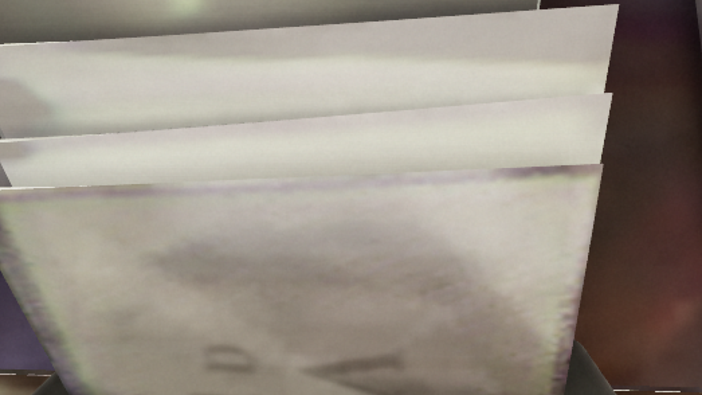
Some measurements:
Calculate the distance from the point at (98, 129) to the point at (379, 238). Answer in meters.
Best guess: 0.015m.
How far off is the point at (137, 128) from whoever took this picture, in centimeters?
7.3cm, roughly.
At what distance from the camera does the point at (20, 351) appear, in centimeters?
The depth is 13.2cm.
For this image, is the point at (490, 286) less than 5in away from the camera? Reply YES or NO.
YES
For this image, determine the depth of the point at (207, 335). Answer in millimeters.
Its depth is about 82mm.
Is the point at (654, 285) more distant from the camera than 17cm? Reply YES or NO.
NO
